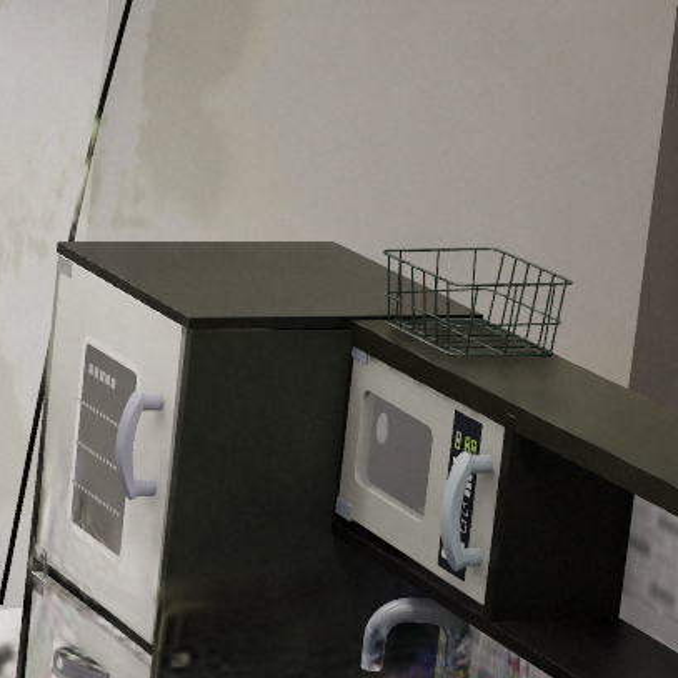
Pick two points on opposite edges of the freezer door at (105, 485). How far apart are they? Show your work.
Physical size ≈ 28.2 cm
Edge pixels: (96, 600), (123, 291)
Size in the image = √((123 − 96)² + (600 − 291)²) = 310 px
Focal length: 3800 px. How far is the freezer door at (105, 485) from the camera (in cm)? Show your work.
Depth = focal length × physical size / size in the image = 3800 × 28.2 / 310 = 345.7 cm
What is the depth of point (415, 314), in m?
3.297
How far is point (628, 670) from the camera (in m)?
2.956
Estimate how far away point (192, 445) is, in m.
3.235
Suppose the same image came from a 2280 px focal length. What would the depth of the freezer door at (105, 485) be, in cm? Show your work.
Depth = focal length × physical size / size in the image = 2280 × 28.2 / 310 = 207.4 cm
